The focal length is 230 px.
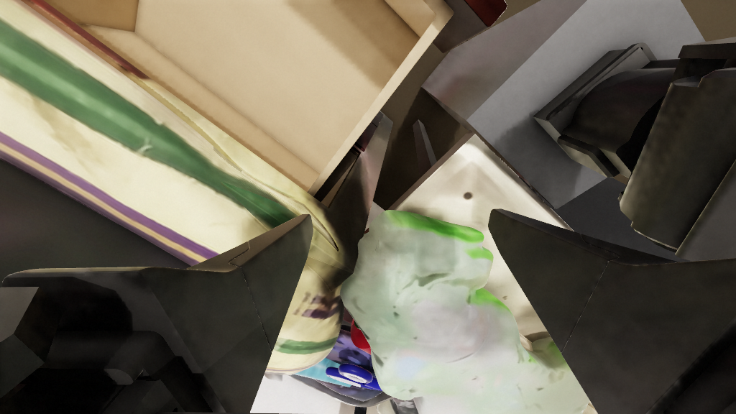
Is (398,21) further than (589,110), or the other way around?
(398,21)

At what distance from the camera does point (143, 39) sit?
38.0 centimetres

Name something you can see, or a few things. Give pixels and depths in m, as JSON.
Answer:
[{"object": "blue scissors", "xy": [351, 371], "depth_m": 0.315}]

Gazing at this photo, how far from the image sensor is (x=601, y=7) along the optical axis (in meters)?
0.162

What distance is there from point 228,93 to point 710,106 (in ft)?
1.712

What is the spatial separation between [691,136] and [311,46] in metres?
0.406

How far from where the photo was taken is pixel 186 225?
0.621 ft

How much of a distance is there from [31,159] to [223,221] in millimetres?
147

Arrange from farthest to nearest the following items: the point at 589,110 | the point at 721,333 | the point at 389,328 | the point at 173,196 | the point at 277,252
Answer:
the point at 389,328 → the point at 173,196 → the point at 589,110 → the point at 277,252 → the point at 721,333

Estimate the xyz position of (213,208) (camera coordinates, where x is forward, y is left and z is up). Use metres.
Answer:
(0.190, 0.129, -0.001)

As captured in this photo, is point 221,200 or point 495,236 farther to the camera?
point 221,200

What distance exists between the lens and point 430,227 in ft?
0.783

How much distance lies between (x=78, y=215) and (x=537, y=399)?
510 millimetres

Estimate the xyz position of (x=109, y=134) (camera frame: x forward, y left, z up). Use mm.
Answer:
(160, 182, 51)

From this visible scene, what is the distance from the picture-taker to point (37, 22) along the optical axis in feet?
0.485

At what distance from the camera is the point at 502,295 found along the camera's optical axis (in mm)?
310

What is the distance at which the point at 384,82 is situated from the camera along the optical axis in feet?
1.191

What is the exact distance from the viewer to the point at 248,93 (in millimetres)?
402
